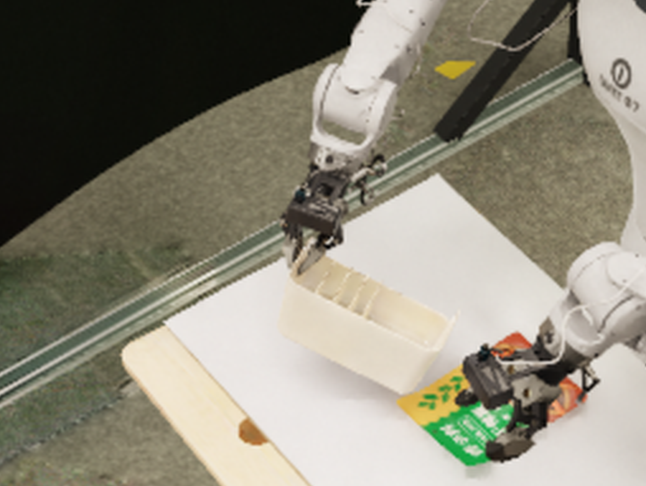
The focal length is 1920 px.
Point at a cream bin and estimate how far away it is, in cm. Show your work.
Location: (311, 301)
Edges: (287, 282), (435, 356)
Apparent size = √((435 − 287)² + (356 − 282)²) = 165 px
Actual size ≈ 22.3 cm
Depth = focal length × actual size / apparent size = 1920 × 22.3 / 165 = 259.5 cm
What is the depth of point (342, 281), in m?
2.731
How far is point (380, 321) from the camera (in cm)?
274.0
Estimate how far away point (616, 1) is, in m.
2.268
